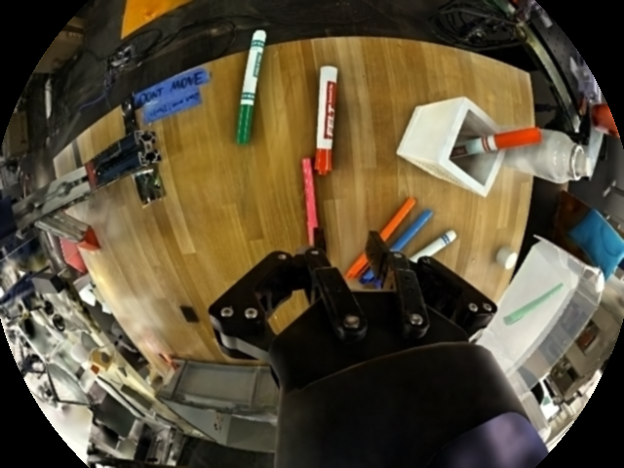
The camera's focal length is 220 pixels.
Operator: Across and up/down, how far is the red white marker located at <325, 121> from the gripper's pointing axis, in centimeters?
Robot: left 1.0, up 9.2
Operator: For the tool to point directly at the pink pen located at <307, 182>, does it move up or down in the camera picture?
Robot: up
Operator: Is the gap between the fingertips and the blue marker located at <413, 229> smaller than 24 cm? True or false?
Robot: true
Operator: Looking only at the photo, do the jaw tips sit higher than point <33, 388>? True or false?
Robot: true
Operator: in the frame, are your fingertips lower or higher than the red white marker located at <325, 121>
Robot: lower
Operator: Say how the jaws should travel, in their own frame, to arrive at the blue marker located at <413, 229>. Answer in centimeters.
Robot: right 10.9, down 3.3, forward 8.9
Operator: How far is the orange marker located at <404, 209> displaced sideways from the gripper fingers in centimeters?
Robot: right 9.0
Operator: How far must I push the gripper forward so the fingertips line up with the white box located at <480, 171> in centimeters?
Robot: 2.3
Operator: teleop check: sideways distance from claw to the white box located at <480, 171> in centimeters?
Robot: right 14.0
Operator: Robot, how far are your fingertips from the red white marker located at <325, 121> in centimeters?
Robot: 12.6
